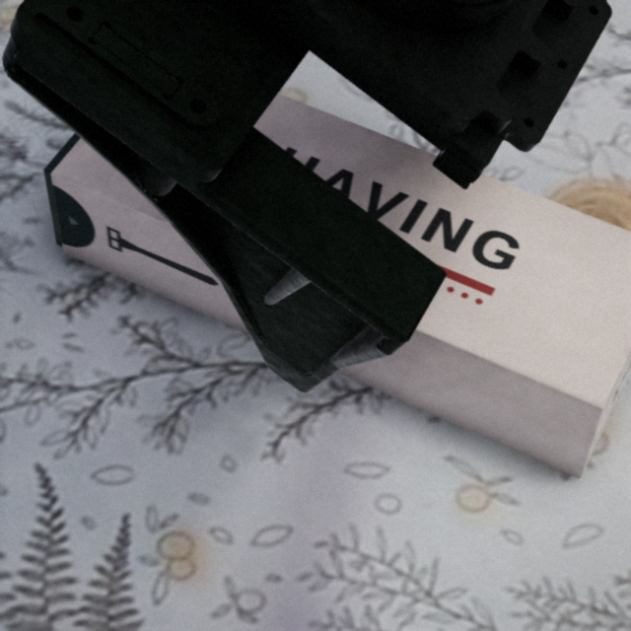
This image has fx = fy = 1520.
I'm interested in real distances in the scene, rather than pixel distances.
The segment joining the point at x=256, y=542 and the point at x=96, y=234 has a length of 3.9 inches.
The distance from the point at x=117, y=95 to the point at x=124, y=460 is 5.1 inches.
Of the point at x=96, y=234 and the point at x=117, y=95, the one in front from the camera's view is the point at x=117, y=95.
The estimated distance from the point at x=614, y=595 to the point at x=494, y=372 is 2.5 inches.
